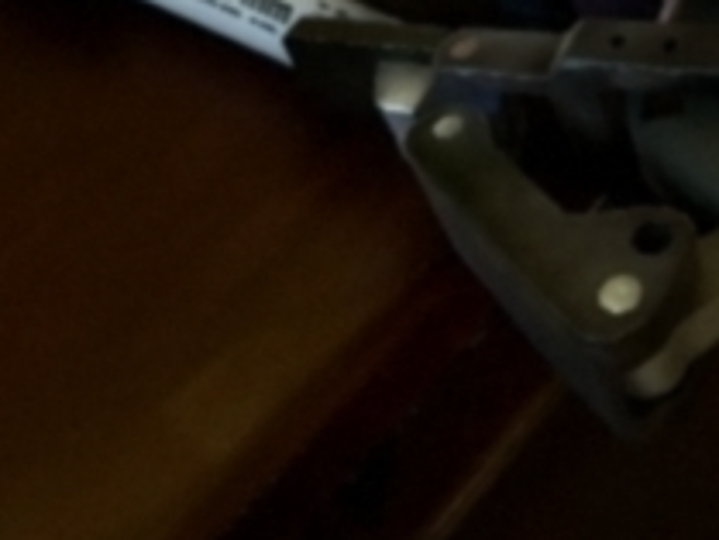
- more remote of the spot at x=400, y=256 and the spot at x=307, y=538: spot at x=307, y=538
- the spot at x=159, y=490 camera depth (cm): 20
- spatial distance the spot at x=15, y=521 to the spot at x=235, y=132 (cm): 8
- the spot at x=400, y=256 ↔ the spot at x=159, y=490 distance (cm): 6
